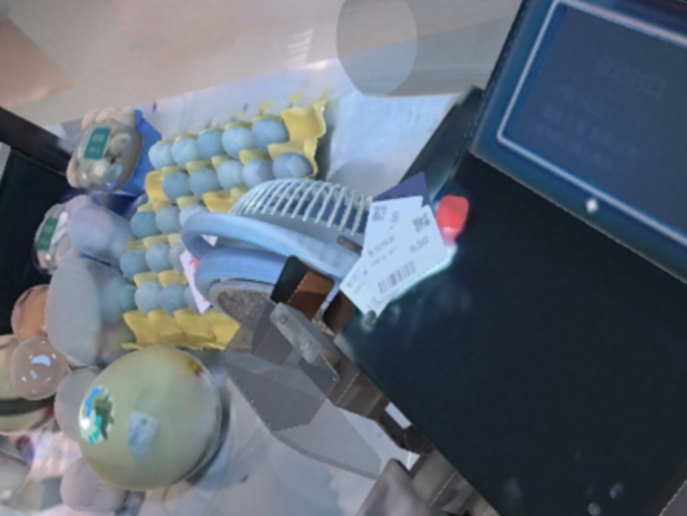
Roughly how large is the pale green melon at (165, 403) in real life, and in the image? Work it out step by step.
Physical span ≈ 15.5 cm
Edge pixels: (95, 474), (203, 366)
Apparent span = √((203 - 95)² + (474 - 366)²) = 153 px
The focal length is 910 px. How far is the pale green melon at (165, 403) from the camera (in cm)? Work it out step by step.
Distance from the camera = focal length · physical span / apparent span = 910 · 15.5 / 153 = 92.2 cm
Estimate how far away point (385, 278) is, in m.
0.403
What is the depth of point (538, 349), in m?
0.340
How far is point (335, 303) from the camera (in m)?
0.478
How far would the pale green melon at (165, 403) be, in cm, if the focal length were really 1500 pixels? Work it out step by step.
Distance from the camera = focal length · physical span / apparent span = 1500 · 15.5 / 153 = 152.0 cm
